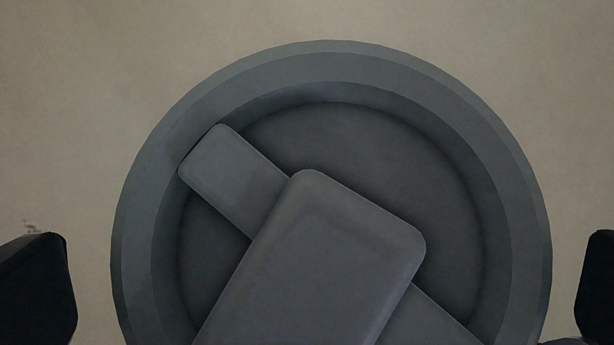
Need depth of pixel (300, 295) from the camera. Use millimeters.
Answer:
about 88 millimeters
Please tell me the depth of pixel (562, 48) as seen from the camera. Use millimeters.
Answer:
about 237 millimeters
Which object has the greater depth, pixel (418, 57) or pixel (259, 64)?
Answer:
pixel (418, 57)
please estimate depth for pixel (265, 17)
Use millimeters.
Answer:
about 239 millimeters
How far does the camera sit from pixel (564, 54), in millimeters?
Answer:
about 237 millimeters
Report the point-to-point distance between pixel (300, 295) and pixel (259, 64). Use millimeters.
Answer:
about 39 millimeters
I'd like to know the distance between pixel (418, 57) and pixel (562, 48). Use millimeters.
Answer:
about 61 millimeters
